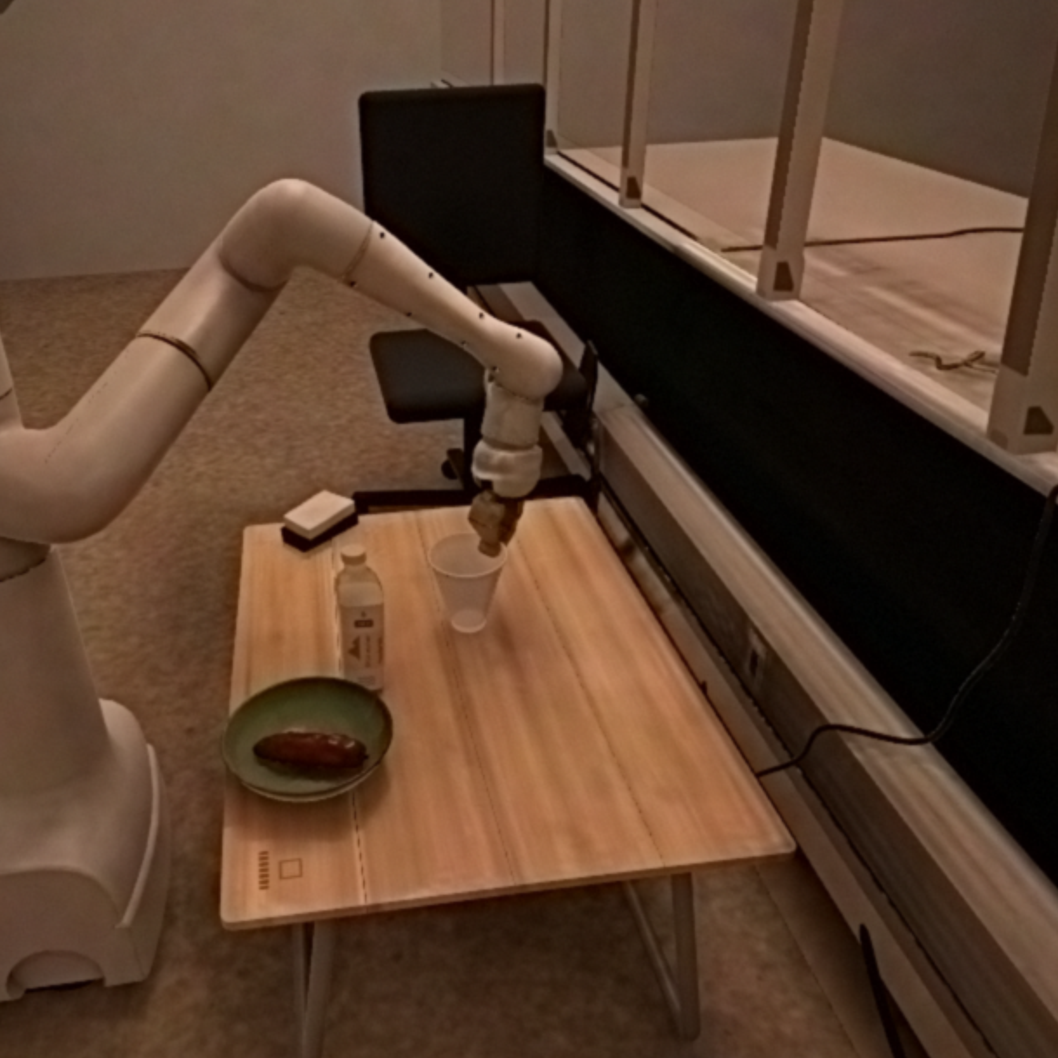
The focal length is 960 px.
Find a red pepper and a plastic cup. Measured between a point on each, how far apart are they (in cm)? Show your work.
Red pepper: at (351, 751), depth ≈ 112.9 cm
Plastic cup: at (459, 586), depth ≈ 131.7 cm
Difference in the image plane ≈ 22.2 cm
Depth difference = 131.7 - 112.9 = 18.8 cm
Distance = √(difference in the image plane² + depth difference²) = √(22.2² + 18.8²) = 29.1 cm
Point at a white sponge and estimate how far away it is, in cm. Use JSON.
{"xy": [318, 520], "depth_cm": 159.5}
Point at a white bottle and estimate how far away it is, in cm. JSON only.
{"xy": [355, 595], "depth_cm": 120.9}
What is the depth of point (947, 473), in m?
1.208
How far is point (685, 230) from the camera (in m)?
1.952
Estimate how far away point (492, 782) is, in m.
1.140
